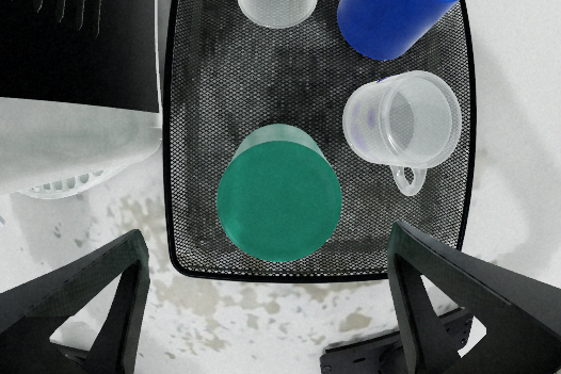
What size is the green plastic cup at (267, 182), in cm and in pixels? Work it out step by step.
Real span ≈ 6.7 cm
Edges: (241, 142), (312, 252)
Span in pixels = √((312 - 241)² + (252 - 142)²) = 131 px
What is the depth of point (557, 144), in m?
0.226
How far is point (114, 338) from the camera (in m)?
0.068
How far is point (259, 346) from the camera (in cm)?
26.2
